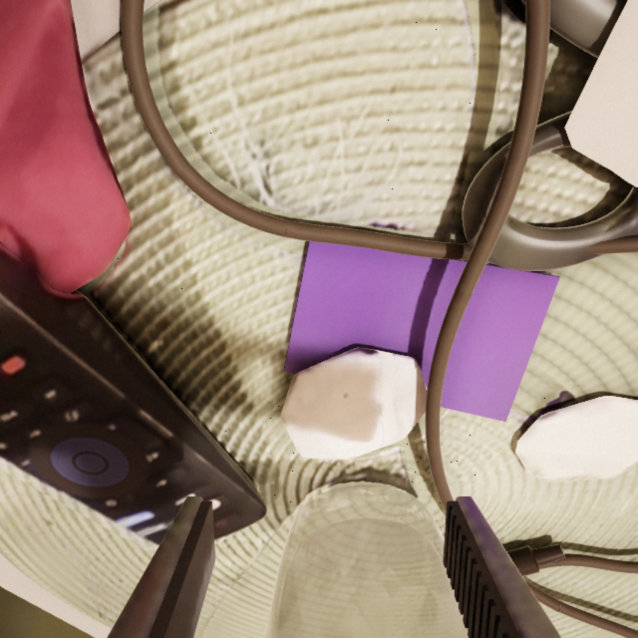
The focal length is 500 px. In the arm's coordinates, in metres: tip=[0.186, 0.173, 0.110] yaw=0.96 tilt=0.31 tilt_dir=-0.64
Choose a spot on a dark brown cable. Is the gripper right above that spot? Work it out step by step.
Dark brown cable: pixel (482, 248)
Where the gripper would land: (328, 413)
Error right in the image ≈ 0.044 m
Error up in the image ≈ 0.073 m
Image right, in the arm's axes = (cos(yaw), sin(yaw)) = (cos(0.96), sin(0.96)) = (0.574, 0.819)
Image up, in the arm's axes = (-sin(yaw), cos(yaw)) = (-0.819, 0.574)
Move = error right × image right + error up × image up = 0.044 × (0.574, 0.819) + 0.073 × (-0.819, 0.574) = (-0.035, 0.078) m
Goal = tip + move = (0.186, 0.173) + (-0.035, 0.078) = (0.151, 0.251) m
Distance to move = √((-0.035)² + 0.078²) = 0.085 m
Lined up (within 0.02 m)? 0.085 ≥ 0.02, so no
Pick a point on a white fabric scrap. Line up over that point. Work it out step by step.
White fabric scrap: pixel (329, 399)
Where the gripper would land: (328, 413)
Error right in the image ≈ 0.001 m
Error up in the image ≈ 0.007 m
Image right, in the arm's axes = (cos(yaw), sin(yaw)) = (cos(0.96), sin(0.96)) = (0.574, 0.819)
Image up, in the arm's axes = (-sin(yaw), cos(yaw)) = (-0.819, 0.574)
Move = error right × image right + error up × image up = 0.001 × (0.574, 0.819) + 0.007 × (-0.819, 0.574) = (-0.005, 0.005) m
Goal = tip + move = (0.186, 0.173) + (-0.005, 0.005) = (0.181, 0.178) m
Distance to move = √((-0.005)² + 0.005²) = 0.007 m
Lined up before moving (within 0.02 m)? 0.007 < 0.02, so yes
